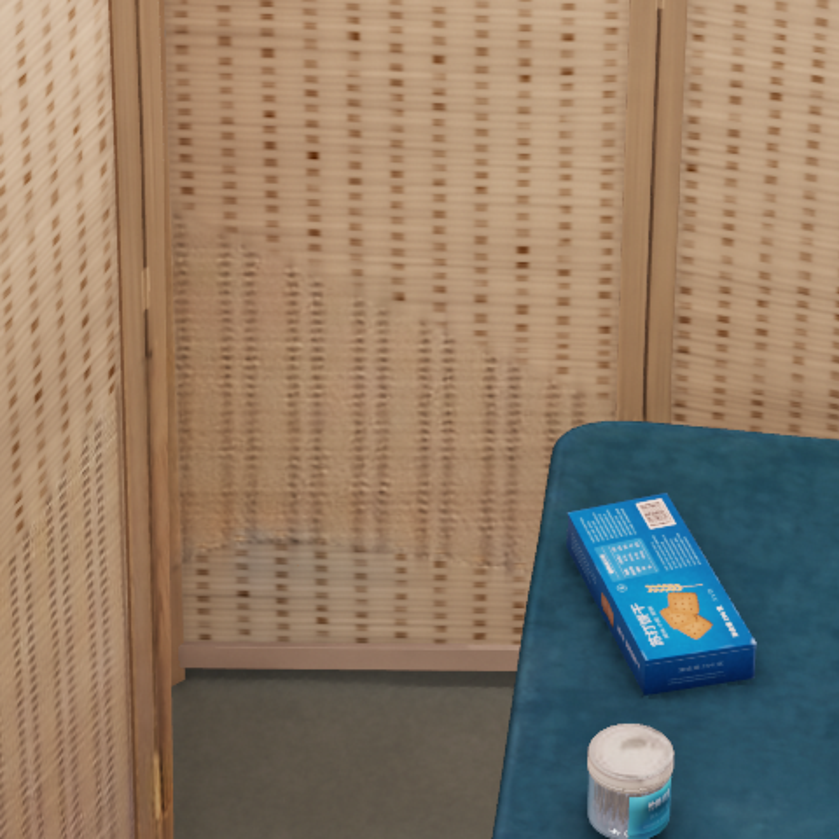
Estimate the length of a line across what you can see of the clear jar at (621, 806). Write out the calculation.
True size ≈ 6.9 cm
Edge pixels: (587, 806), (669, 808)
Size in pixels = √((669 − 587)² + (808 − 806)²) = 82 px
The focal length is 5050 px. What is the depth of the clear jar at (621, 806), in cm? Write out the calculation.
Distance from the camera = focal length × true size ÷ size in pixels = 5050 × 6.9 ÷ 82 = 424.9 cm
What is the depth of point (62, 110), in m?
4.290
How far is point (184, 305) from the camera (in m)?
5.180
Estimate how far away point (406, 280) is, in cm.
516.1
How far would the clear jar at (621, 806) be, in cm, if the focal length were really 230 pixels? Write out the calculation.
Distance from the camera = focal length × true size ÷ size in pixels = 230 × 6.9 ÷ 82 = 19.4 cm
